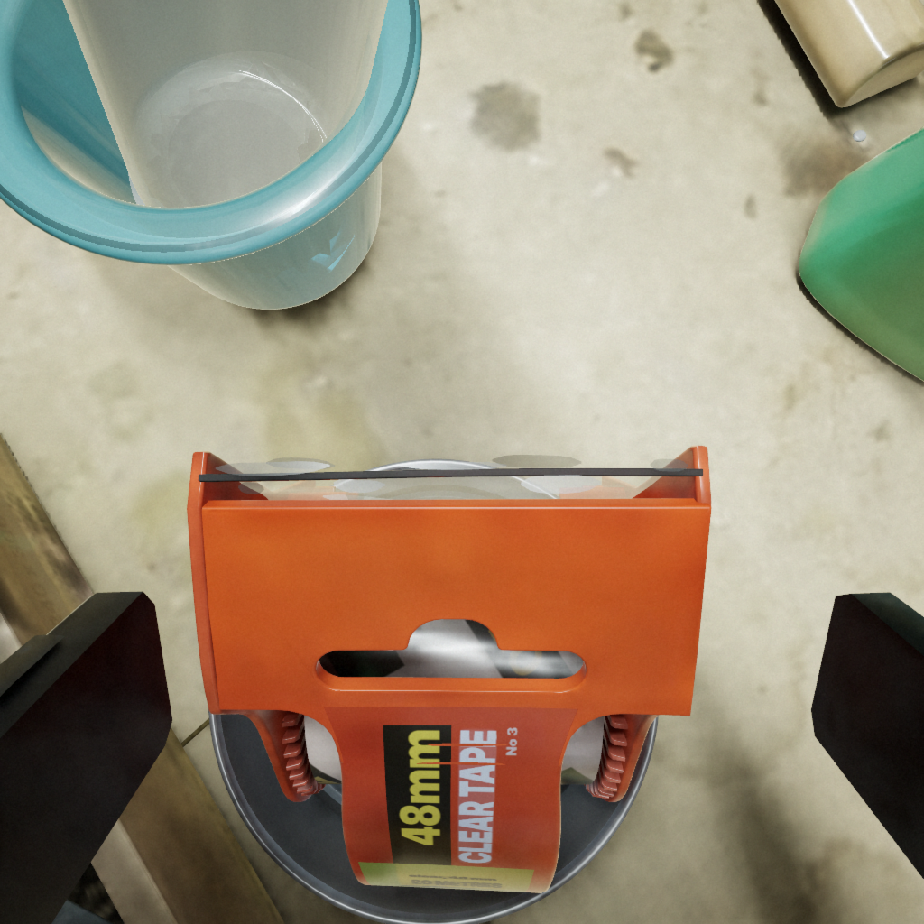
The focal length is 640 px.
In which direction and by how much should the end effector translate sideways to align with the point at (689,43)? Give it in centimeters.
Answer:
right by 6.0 cm
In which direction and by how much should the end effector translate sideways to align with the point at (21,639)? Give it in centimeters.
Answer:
left by 8.4 cm
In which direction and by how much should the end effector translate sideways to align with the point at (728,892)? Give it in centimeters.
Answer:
right by 5.8 cm
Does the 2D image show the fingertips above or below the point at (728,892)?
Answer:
above
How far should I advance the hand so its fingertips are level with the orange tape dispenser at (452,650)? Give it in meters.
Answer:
roughly 0.007 m
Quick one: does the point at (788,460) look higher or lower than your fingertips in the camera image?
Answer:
higher
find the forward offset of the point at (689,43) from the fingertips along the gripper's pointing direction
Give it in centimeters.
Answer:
roughly 12.0 cm
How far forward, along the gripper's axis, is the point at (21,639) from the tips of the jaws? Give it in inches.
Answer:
roughly 0.7 in
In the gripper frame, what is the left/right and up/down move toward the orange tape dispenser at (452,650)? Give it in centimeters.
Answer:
left by 0.5 cm, down by 1.2 cm
